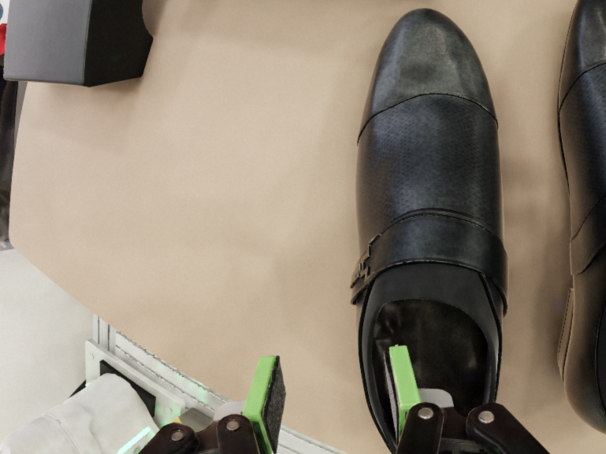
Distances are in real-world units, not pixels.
The vector from the spot at column 208, row 270 to the spot at column 152, row 430 has a length of 38.7 cm.
The picture puts the spot at column 135, row 188 at a depth of 32.9 cm.
The Euclidean distance from the spot at column 560, row 297 to the spot at column 191, row 410 measures 51.1 cm.
From the viewpoint of this photo, the spot at column 19, row 311 is 117.3 cm away.
